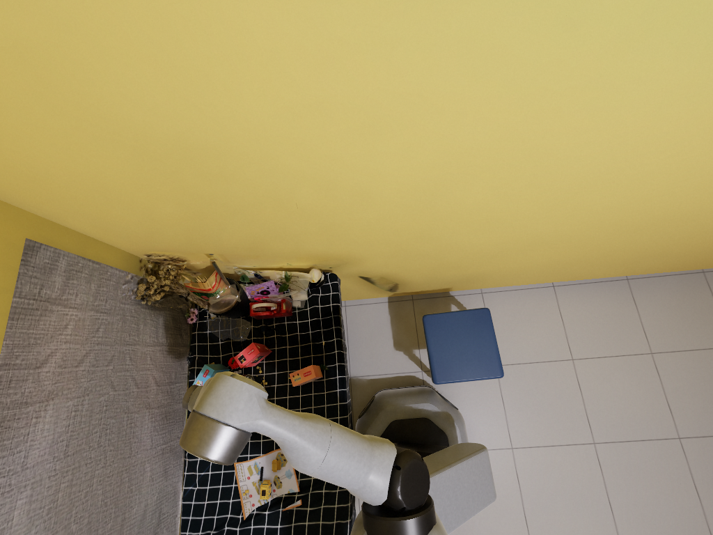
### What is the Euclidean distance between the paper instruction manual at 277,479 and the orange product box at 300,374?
356mm.

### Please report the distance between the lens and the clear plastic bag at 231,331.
1159mm.

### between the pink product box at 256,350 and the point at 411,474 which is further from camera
The pink product box at 256,350.

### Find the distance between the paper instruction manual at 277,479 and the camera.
1032mm.

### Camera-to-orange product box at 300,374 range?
1012mm.

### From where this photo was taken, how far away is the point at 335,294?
1185mm.

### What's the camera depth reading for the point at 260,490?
1005mm.

